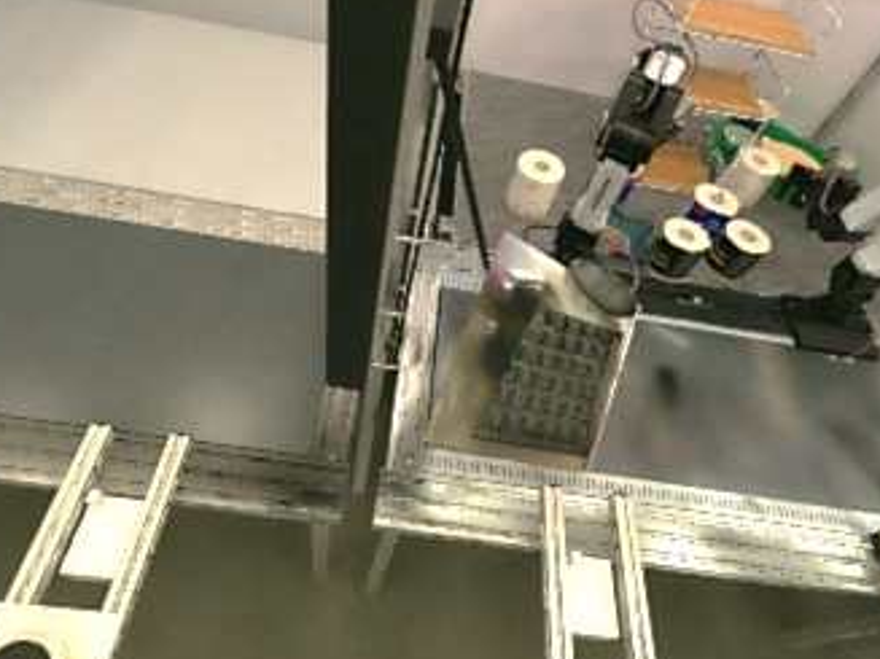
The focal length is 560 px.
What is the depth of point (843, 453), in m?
1.043
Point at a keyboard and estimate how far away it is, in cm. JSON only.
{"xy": [558, 418], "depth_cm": 58.2}
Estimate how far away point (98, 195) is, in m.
1.158
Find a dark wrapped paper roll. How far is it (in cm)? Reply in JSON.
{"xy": [671, 264], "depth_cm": 121.9}
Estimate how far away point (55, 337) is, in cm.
94.6
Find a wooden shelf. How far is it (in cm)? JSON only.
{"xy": [738, 28], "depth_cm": 117.9}
